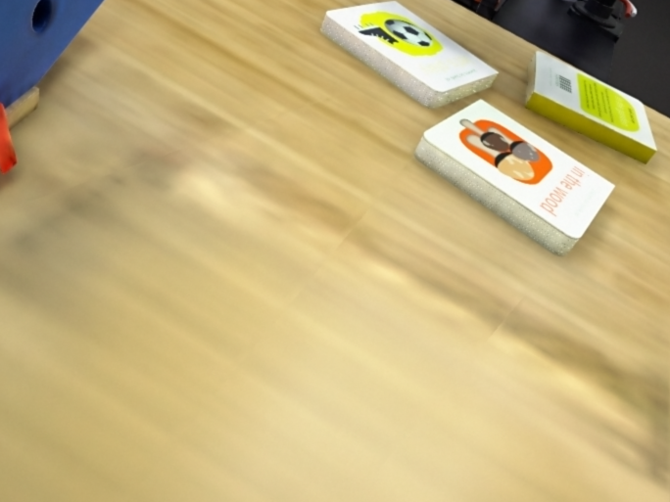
How far is the white board book seen at (594, 103) from me, looking through this camera?
a) 48.4 centimetres b) 23.1 centimetres
Answer: a
Find the distance between the spot at (281, 79) and the camera.
a) 18.9 centimetres b) 37.2 centimetres c) 26.5 centimetres
Answer: b
How far into the scene is the spot at (632, 280), counting from the camera?
a) 34.4 centimetres b) 102.0 centimetres c) 20.0 centimetres d) 59.2 centimetres
Answer: a
Which one is closer to the lens, the spot at (390, 197) or the spot at (635, 432), in this image?
a) the spot at (635, 432) b) the spot at (390, 197)
Answer: a
The spot at (202, 455) is how far from the camera?
a) 95.2 centimetres b) 32.6 centimetres c) 19.1 centimetres d) 55.8 centimetres
Answer: c
